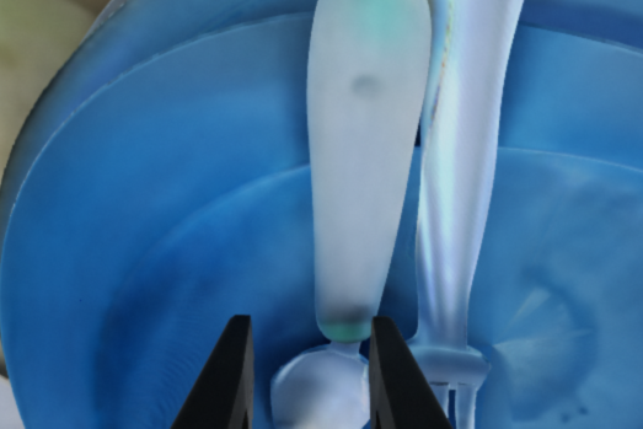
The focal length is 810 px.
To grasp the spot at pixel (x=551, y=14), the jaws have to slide right.
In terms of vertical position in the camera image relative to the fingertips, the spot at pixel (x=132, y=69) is further up.
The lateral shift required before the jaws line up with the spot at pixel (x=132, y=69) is 2.7 centimetres left.
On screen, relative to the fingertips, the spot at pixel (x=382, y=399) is lower.
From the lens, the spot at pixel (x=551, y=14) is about 13.6 centimetres away.
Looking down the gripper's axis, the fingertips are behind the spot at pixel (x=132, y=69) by 1.3 centimetres.
